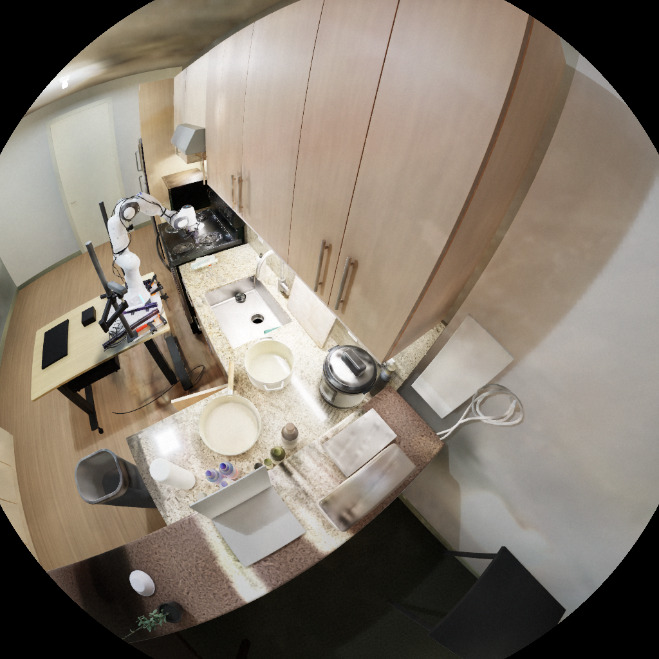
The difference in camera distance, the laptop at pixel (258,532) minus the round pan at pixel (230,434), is -13.3 in.
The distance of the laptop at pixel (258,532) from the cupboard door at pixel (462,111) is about 48.3 in.
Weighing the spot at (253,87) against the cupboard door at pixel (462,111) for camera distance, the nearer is the cupboard door at pixel (462,111).
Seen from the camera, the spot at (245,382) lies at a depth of 47.7 in.
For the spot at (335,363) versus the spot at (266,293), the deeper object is the spot at (266,293).
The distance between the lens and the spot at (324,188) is 22.8 in.
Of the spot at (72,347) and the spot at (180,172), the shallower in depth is the spot at (72,347).
